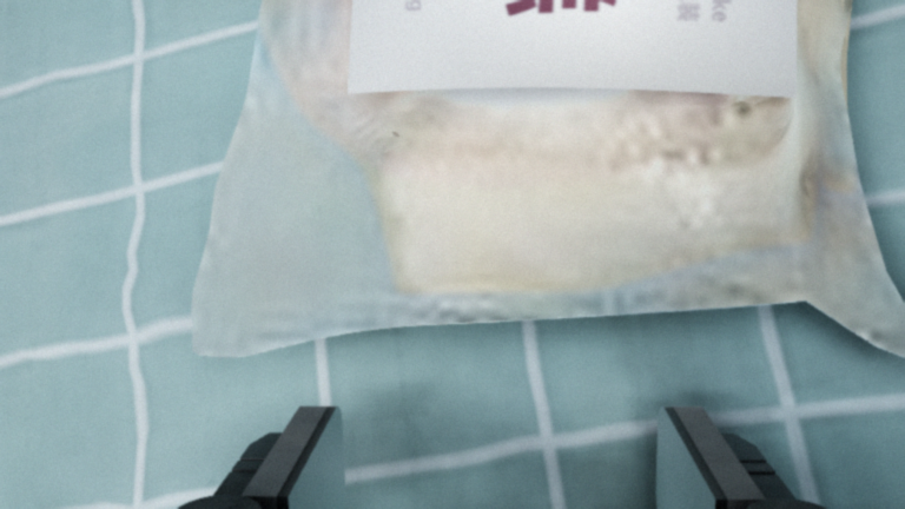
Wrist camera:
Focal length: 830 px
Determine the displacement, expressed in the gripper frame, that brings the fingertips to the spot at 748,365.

right by 5 cm, up by 1 cm, forward by 1 cm

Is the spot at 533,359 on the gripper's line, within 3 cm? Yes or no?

yes

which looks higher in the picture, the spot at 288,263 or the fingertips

the spot at 288,263

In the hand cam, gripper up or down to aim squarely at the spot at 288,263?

up

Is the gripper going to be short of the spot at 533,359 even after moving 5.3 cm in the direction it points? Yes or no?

no

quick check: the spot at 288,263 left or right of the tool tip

left

